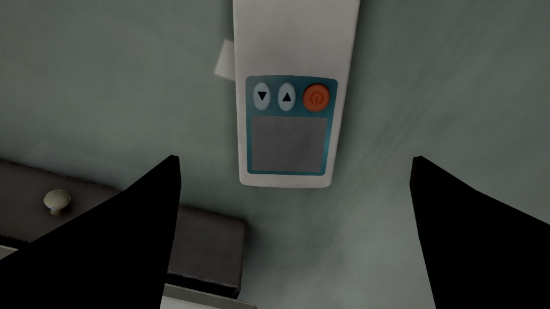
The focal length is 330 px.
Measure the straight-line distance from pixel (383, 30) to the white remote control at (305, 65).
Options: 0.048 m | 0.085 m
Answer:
0.048 m
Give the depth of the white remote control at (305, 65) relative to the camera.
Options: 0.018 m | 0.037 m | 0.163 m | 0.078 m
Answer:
0.163 m
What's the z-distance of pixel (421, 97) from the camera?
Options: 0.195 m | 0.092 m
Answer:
0.195 m
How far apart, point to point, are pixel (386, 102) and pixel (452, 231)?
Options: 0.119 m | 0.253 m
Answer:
0.119 m
